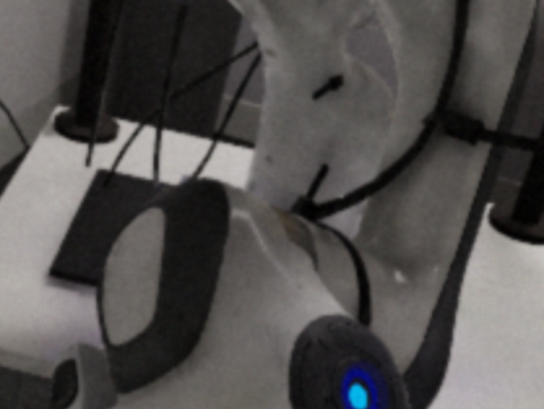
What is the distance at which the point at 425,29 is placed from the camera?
23.58 inches

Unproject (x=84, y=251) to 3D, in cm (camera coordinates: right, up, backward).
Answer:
(-18.1, -4.6, -114.0)

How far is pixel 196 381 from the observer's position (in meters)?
0.490

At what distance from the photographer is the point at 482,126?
59.6 centimetres

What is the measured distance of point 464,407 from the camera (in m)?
1.084

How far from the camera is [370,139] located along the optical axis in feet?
3.334

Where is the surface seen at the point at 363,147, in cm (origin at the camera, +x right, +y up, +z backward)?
(7.3, 4.7, -101.5)

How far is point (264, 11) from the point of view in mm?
955

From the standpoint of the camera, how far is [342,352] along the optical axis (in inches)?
18.91

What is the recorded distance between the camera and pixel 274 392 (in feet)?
1.509

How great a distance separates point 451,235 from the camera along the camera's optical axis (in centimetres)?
60.6

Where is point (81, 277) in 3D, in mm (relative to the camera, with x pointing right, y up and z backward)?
(-177, -68, -1100)
